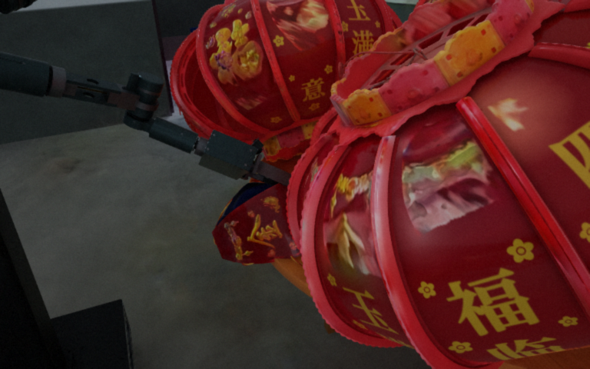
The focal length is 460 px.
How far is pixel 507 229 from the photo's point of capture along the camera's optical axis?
1.290 ft

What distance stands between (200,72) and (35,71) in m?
0.659

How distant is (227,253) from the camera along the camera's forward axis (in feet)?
3.070

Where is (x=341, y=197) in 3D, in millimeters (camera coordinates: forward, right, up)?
(532, 54, -15)

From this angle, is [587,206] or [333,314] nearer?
[587,206]

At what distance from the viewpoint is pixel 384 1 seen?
3.366ft

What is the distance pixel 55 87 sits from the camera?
0.691 meters

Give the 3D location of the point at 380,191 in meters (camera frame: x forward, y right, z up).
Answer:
(0.457, 0.085, -0.007)

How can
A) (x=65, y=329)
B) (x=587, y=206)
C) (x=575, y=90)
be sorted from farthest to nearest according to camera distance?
(x=65, y=329)
(x=575, y=90)
(x=587, y=206)

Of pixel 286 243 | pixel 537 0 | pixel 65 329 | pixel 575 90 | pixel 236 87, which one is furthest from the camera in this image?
pixel 65 329

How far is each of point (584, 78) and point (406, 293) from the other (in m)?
0.251

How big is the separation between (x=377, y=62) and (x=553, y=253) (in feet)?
1.374

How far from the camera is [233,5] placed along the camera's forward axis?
1003 millimetres

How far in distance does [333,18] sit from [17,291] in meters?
0.908

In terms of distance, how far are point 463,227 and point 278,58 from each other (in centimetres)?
62.7

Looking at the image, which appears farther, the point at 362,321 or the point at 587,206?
the point at 362,321

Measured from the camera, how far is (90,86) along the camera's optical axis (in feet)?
2.375

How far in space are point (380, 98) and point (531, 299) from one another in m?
0.250

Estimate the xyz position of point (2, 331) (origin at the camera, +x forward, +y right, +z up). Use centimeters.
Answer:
(104.4, -66.5, -33.5)

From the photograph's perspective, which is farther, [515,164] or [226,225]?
[226,225]

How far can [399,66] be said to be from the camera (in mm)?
658

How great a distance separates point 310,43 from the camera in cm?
94.1

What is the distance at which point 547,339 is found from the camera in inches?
16.82
